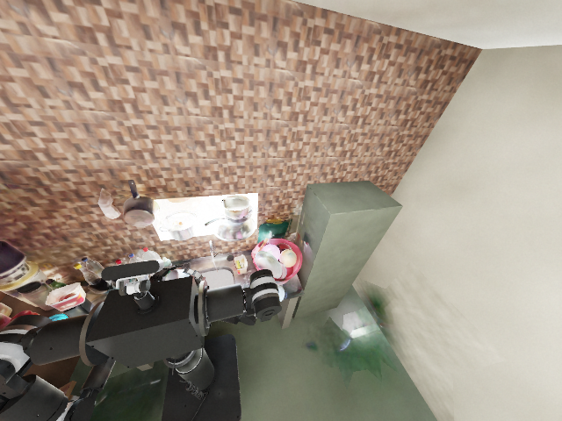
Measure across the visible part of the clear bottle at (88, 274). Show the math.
Physical size ≈ 21.6 cm
Edge pixels: (76, 263), (97, 283)
Apparent size = √((97 − 76)² + (283 − 263)²) = 29 px
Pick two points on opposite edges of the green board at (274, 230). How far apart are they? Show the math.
Physical size ≈ 29.1 cm
Edge pixels: (258, 234), (287, 227)
Apparent size = √((287 − 258)² + (234 − 227)²) = 30 px
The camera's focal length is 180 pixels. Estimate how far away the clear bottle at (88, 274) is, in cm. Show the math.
Distance = focal length × physical size ÷ apparent size = 180 × 21.6 ÷ 29 = 134.1 cm
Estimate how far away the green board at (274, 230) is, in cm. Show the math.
Distance = focal length × physical size ÷ apparent size = 180 × 29.1 ÷ 30 = 174.6 cm
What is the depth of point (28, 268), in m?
1.162
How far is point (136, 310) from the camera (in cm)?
62.9
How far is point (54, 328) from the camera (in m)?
0.616
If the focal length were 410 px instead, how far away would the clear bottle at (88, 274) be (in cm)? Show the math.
Distance = focal length × physical size ÷ apparent size = 410 × 21.6 ÷ 29 = 305.4 cm
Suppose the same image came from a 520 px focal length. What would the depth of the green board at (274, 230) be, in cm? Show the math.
Distance = focal length × physical size ÷ apparent size = 520 × 29.1 ÷ 30 = 504.4 cm
